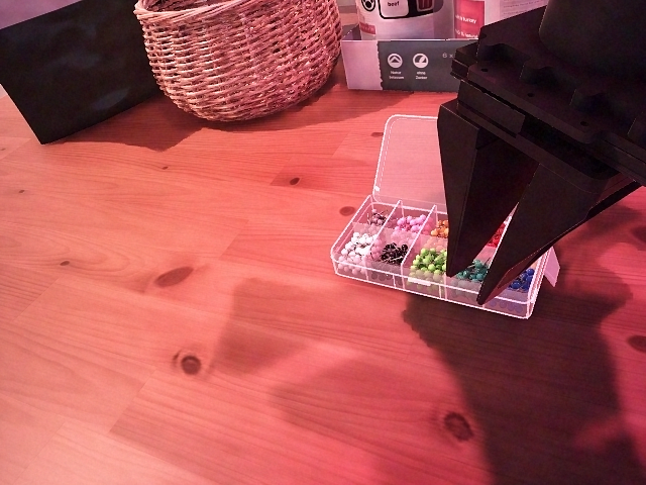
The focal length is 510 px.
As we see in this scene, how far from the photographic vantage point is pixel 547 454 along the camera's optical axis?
228 millimetres

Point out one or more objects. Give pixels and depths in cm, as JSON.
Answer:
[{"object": "brown wicker basket", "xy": [246, 74], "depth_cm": 49.2}]

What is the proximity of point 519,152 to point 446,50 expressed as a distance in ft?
0.998

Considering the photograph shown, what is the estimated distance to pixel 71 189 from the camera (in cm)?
50.9

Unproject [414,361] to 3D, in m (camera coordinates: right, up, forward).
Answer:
(0.050, -0.064, 0.279)

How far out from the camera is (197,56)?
0.485 meters

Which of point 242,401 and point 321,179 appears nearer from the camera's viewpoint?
point 242,401

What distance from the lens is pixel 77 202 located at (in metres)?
0.486

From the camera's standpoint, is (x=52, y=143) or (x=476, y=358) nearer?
(x=476, y=358)

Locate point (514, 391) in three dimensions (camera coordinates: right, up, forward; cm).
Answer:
(9.4, -7.4, 25.4)

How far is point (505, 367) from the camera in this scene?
26.5cm

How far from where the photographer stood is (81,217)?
46.4cm

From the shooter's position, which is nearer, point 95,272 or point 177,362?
point 177,362

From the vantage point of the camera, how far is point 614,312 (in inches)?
10.89

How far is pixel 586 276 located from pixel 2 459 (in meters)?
0.346

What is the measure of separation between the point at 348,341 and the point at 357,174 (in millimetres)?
173

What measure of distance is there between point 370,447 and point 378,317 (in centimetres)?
8.1

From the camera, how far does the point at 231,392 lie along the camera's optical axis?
0.287 m
